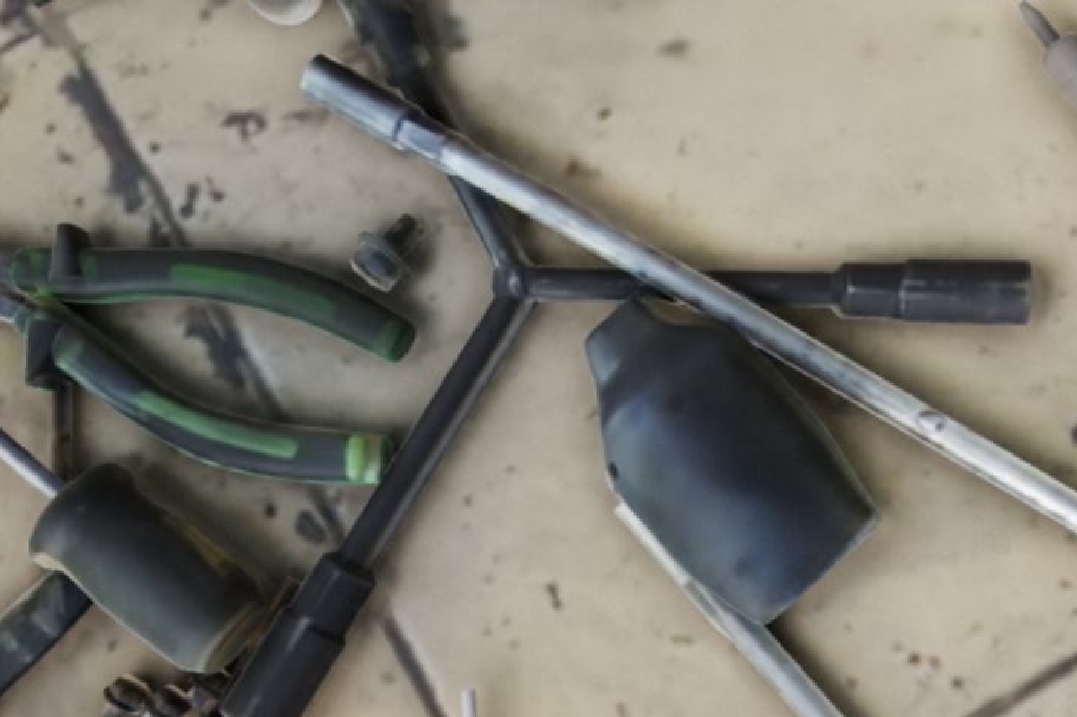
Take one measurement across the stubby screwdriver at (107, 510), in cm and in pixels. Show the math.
Actual span: about 3.0 cm
Endpoints: (62, 571), (133, 476)
Apparent span = sqrt((133 - 62)^2 + (571 - 476)^2) = 119 px
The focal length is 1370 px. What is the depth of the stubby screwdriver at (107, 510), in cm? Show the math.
Distance = focal length * actual span / apparent span = 1370 * 3.0 / 119 = 34.5 cm
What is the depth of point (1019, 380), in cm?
36.8
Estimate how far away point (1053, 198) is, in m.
0.372
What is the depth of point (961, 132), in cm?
37.4
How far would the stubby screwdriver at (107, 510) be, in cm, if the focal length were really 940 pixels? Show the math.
Distance = focal length * actual span / apparent span = 940 * 3.0 / 119 = 23.7 cm
